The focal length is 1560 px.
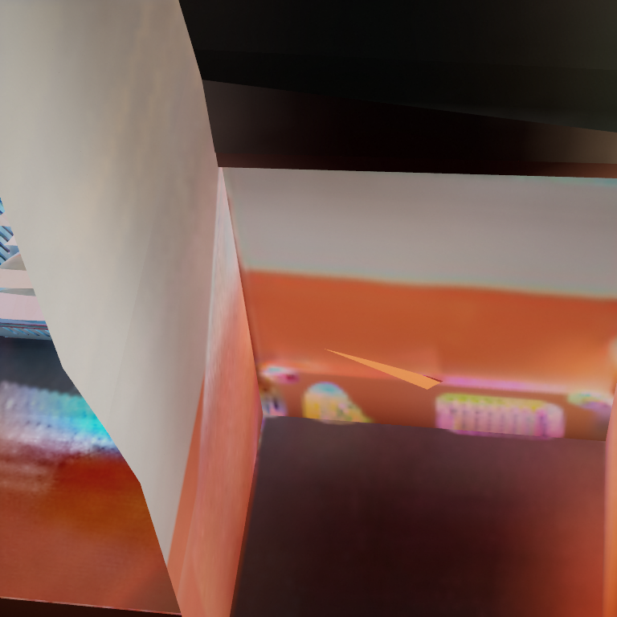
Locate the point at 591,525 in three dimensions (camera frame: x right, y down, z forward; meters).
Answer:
(0.162, 0.125, 0.896)

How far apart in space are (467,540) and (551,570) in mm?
50

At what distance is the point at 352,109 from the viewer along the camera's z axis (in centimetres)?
70.4

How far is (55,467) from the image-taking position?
3.084 feet

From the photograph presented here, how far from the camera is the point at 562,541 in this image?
2.925 ft

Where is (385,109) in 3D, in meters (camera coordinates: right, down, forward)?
(0.034, -0.089, 0.702)

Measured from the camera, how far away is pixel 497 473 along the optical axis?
0.919 m

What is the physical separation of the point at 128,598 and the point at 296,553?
9.9 cm

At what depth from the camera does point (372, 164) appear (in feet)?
2.416

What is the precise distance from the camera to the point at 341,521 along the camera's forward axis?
90.8 cm

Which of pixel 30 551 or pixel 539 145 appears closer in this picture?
pixel 539 145

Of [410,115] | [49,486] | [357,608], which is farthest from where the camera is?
[49,486]

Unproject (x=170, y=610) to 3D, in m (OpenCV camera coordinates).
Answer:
(-0.078, 0.170, 0.883)

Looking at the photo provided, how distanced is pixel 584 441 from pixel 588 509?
0.045 meters

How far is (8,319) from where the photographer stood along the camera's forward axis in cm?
93.7

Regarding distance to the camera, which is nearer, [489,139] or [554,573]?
[489,139]

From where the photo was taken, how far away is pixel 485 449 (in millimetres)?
929

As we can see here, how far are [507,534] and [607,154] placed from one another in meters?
0.272

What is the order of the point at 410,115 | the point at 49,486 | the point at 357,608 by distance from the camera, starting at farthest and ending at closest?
the point at 49,486 > the point at 357,608 > the point at 410,115

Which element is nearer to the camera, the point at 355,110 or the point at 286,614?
the point at 355,110

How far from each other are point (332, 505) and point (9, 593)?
0.192 m

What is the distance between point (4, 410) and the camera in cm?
96.5

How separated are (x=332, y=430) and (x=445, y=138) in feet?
0.913
